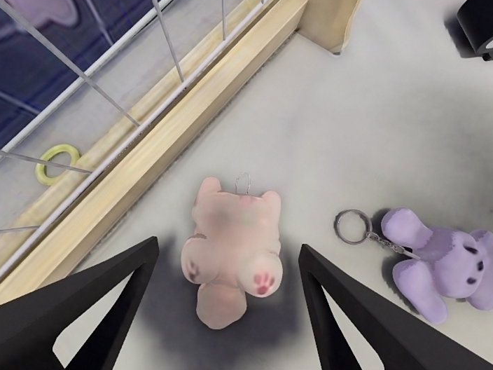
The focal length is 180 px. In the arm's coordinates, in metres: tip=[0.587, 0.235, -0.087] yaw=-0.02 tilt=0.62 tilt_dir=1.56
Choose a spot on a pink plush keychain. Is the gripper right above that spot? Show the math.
Pink plush keychain: pixel (244, 247)
Spot straight below the gripper: (228, 245)
Offset right in the picture ≈ 0.011 m
Offset up in the picture ≈ -0.001 m
Picture right, in the arm's axes = (cos(yaw), sin(yaw)) = (cos(-0.02), sin(-0.02)) = (1.000, -0.020)
Picture up, in the arm's axes = (-sin(yaw), cos(yaw)) = (0.020, 1.000)
Move = offset right · picture right + offset up · picture up = 0.011 · (1.000, -0.020) + (-0.001) · (0.020, 1.000) = (0.011, -0.001) m
Goal = tip + move = (0.587, 0.235) + (0.011, -0.001) = (0.598, 0.234) m
Length of the move = √(0.011² + (-0.001)²) = 0.011 m
Lined up (within 0.02 m)? 0.011 < 0.02, so yes
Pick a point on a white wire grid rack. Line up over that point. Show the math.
White wire grid rack: pixel (175, 115)
Spot straight below the gripper: (228, 245)
Offset right in the picture ≈ -0.052 m
Offset up in the picture ≈ 0.096 m
Picture right, in the arm's axes = (cos(yaw), sin(yaw)) = (cos(-0.02), sin(-0.02)) = (1.000, -0.020)
Picture up, in the arm's axes = (-sin(yaw), cos(yaw)) = (0.020, 1.000)
Move = offset right · picture right + offset up · picture up = -0.052 · (1.000, -0.020) + 0.096 · (0.020, 1.000) = (-0.050, 0.097) m
Goal = tip + move = (0.587, 0.235) + (-0.050, 0.097) = (0.537, 0.332) m
Length of the move = √((-0.050)² + 0.097²) = 0.109 m
Lined up already (within 0.02 m)? 0.109 ≥ 0.02, so no
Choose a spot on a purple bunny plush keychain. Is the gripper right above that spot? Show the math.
Purple bunny plush keychain: pixel (468, 277)
Spot straight below the gripper: (228, 245)
Offset right in the picture ≈ 0.161 m
Offset up in the picture ≈ -0.010 m
Picture right, in the arm's axes = (cos(yaw), sin(yaw)) = (cos(-0.02), sin(-0.02)) = (1.000, -0.020)
Picture up, in the arm's axes = (-sin(yaw), cos(yaw)) = (0.020, 1.000)
Move = offset right · picture right + offset up · picture up = 0.161 · (1.000, -0.020) + (-0.010) · (0.020, 1.000) = (0.161, -0.013) m
Goal = tip + move = (0.587, 0.235) + (0.161, -0.013) = (0.748, 0.222) m
Length of the move = √(0.161² + (-0.013)²) = 0.162 m
Lined up (within 0.02 m)? 0.162 ≥ 0.02, so no
